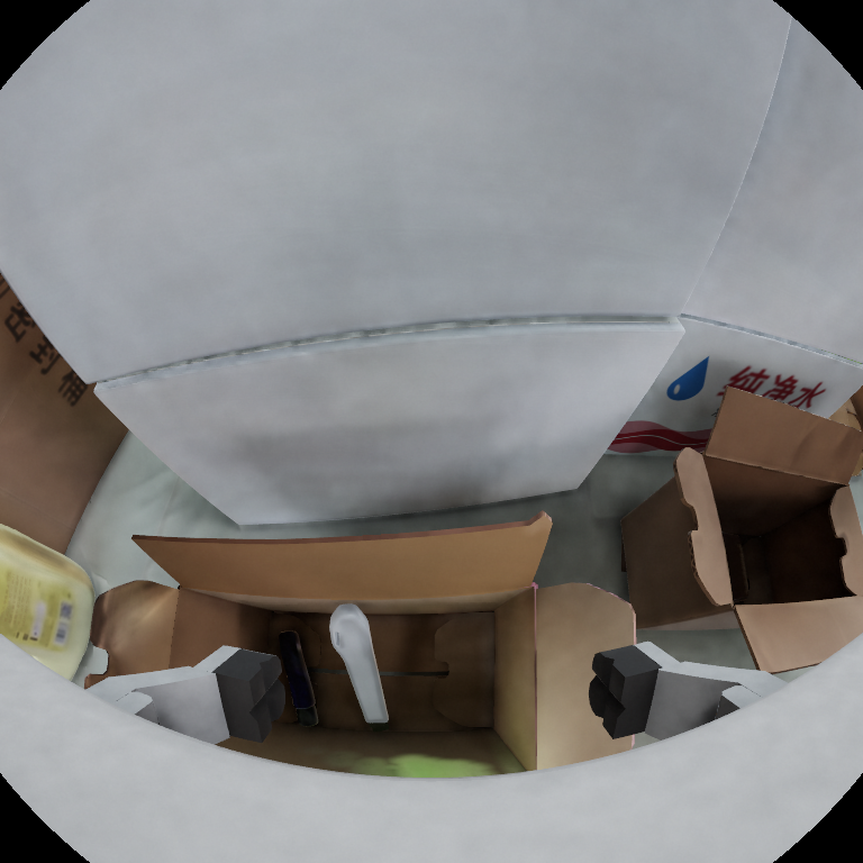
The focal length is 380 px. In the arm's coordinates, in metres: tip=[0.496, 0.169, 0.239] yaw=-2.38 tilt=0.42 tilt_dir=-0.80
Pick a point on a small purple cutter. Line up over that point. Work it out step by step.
Small purple cutter: pixel (300, 687)
Where the gripper would land: (436, 653)
Gap right in the picture ≈ -0.111 m
Gap up in the picture ≈ -0.037 m
Picture right, in the arm's axes = (cos(yaw), sin(yaw)) = (cos(-2.38), sin(-2.38)) = (-0.724, -0.690)
Picture up, in the arm's axes = (-sin(yaw), cos(yaw)) = (0.690, -0.724)
Move = gap right × picture right + gap up × picture up = -0.111 × (-0.724, -0.690) + (-0.037) × (0.690, -0.724) = (0.055, 0.103) m
Target = tip + move = (0.496, 0.169) + (0.055, 0.103) = (0.551, 0.272) m
Length of the move = √(0.055² + 0.103²) = 0.117 m
Lined up before the move (within 0.02 m)? 0.117 ≥ 0.02, so no
